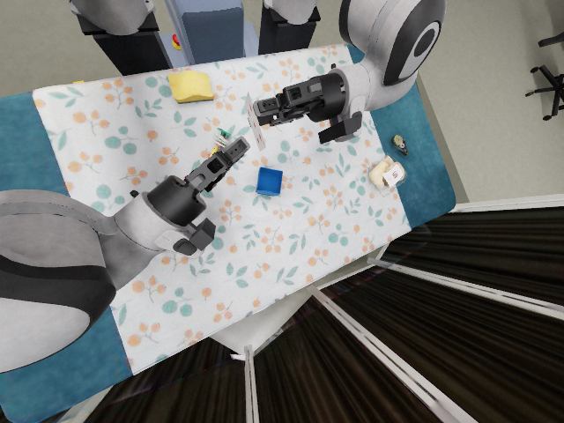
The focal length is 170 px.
Query: Depth reading at the surface at (226,261)? Use centimeters. Digits only.
Result: 46.1
Query: Depth estimate for the yellow sponge at (198,85), please. Use centimeters. Digits only.
Result: 45.5
Query: What is the depth value of the blue box at (273,183)? Use centimeters. Digits only.
Result: 48.7
Query: As seen in the photo, which lies farther from the camera: the surface at (302,4) or the surface at (34,188)?
Result: surface at (302,4)
Query: Would you say the surface at (250,318) is behind the surface at (303,194), depth-wise, from the camera's view?
Result: Yes.
Query: Determine whether the surface at (10,330) is positioned farther from the camera than the surface at (68,123).
Result: No.
